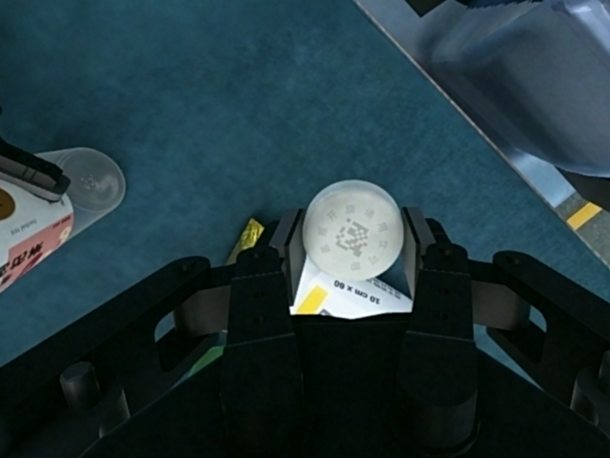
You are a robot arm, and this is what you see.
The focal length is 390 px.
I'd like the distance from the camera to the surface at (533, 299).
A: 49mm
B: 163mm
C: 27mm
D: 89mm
D: 89mm
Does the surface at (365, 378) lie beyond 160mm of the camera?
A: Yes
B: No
B: No
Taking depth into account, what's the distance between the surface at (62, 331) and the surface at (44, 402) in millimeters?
17mm.
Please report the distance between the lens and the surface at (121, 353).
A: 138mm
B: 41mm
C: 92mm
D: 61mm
C: 92mm
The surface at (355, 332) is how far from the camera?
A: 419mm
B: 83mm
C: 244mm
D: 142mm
B: 83mm
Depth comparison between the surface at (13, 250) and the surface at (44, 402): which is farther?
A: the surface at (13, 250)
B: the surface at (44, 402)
A: the surface at (13, 250)
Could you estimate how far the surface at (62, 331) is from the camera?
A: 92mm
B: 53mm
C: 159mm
A: 92mm
